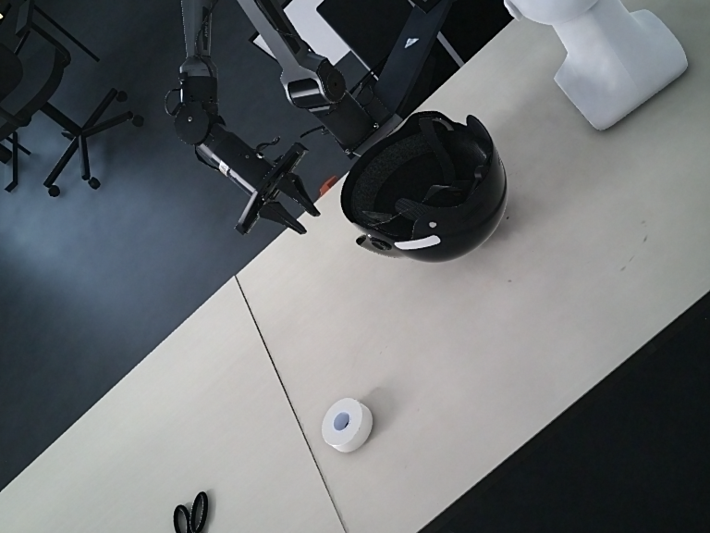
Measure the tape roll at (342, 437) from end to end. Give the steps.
True span ≈ 7.3 cm
Endpoints: (333, 447), (360, 403)
Span in the image = √((360 - 333)² + (447 - 403)²) = 52 px
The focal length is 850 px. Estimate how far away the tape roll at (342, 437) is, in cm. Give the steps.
Depth = focal length · true span / span in the image = 850 · 7.3 / 52 = 119.3 cm
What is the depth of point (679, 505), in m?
1.654
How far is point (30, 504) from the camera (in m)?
1.628
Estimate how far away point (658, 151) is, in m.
1.165
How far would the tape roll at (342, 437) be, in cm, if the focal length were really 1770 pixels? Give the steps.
Depth = focal length · true span / span in the image = 1770 · 7.3 / 52 = 248.5 cm
